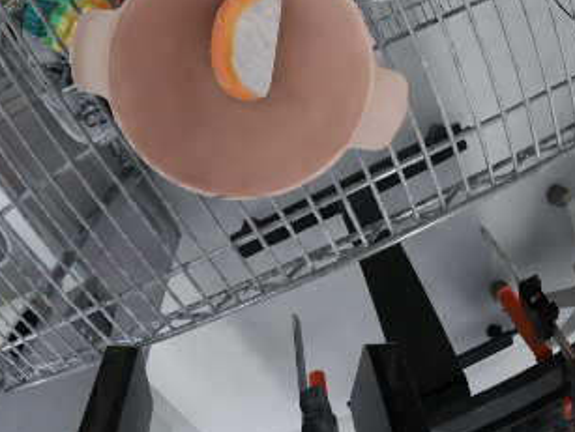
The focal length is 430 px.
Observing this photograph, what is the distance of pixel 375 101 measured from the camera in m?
0.185

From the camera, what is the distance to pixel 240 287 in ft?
1.057

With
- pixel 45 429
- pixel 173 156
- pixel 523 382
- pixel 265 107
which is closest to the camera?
pixel 173 156

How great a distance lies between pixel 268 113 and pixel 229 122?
0.023 m

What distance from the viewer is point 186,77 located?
223 millimetres

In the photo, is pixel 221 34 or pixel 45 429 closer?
pixel 221 34

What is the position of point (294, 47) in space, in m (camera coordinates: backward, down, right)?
(-0.220, -0.092, 0.005)

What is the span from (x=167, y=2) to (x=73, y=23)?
0.464m

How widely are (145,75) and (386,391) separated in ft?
0.627

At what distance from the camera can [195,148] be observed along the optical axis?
0.224 meters

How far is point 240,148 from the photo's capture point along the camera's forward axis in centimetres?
23.3

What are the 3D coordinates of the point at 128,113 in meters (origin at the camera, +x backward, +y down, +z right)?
(-0.190, -0.050, -0.076)

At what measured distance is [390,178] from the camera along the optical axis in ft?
3.175

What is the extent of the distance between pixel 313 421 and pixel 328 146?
11.15 inches

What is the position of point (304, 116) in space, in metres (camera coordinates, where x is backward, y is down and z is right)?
(-0.229, -0.054, 0.010)

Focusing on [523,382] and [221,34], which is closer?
[221,34]

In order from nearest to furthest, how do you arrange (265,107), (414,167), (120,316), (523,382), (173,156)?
1. (173,156)
2. (265,107)
3. (523,382)
4. (120,316)
5. (414,167)

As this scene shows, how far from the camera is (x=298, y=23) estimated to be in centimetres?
21.1

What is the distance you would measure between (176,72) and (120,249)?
2.111ft

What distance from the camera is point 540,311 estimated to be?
0.341 meters

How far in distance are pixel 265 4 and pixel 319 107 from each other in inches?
2.52

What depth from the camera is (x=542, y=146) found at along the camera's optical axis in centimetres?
28.0

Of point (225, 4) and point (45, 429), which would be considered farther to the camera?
point (45, 429)
